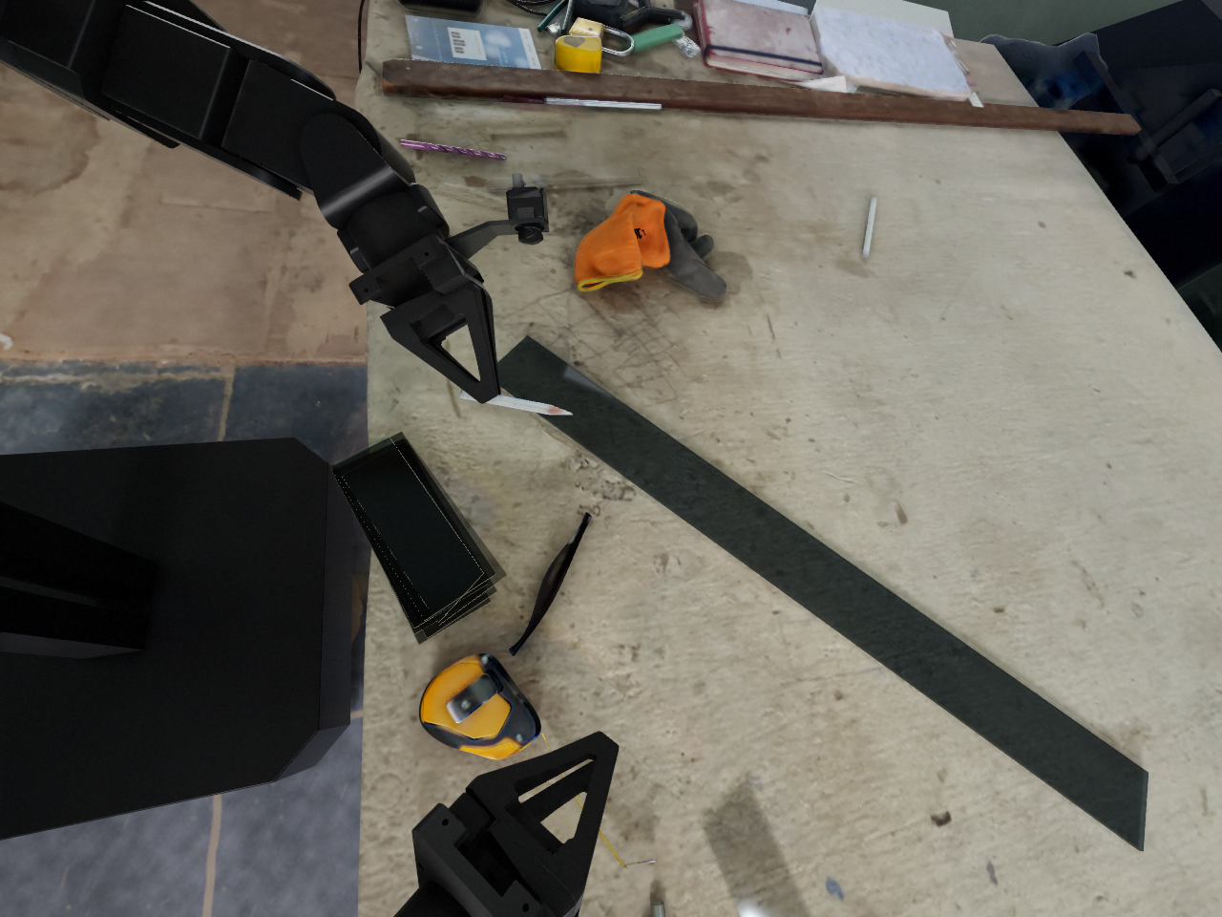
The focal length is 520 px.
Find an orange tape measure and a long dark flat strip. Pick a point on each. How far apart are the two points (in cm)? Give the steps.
Orange tape measure: at (497, 723), depth: about 37.2 cm
Long dark flat strip: at (1113, 790), depth: about 47.1 cm
Difference across the image: about 55.2 cm
Depth difference = 47.1 - 37.2 = 9.9 cm
Total distance = sqrt(difference across the image^2 + depth difference^2) = sqrt(55.2^2 + 9.9^2) = 56.1 cm
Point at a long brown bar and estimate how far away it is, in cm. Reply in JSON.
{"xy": [574, 87], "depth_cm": 72.0}
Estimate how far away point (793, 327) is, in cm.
63.6
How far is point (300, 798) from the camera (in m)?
1.004
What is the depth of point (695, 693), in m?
0.438
